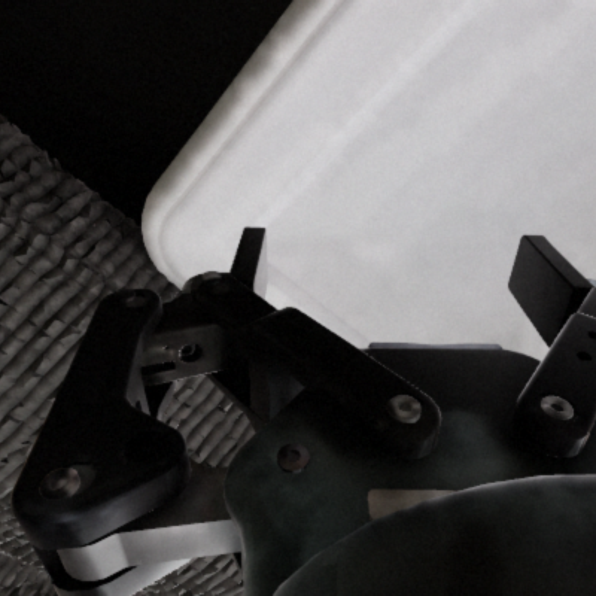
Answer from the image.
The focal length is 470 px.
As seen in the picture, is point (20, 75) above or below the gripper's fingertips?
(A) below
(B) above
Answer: B
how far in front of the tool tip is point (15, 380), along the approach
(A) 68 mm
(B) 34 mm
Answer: A
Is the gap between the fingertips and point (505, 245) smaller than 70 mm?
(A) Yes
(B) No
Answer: B
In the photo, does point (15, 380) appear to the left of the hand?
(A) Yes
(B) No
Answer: A
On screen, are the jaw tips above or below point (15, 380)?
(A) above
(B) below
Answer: A
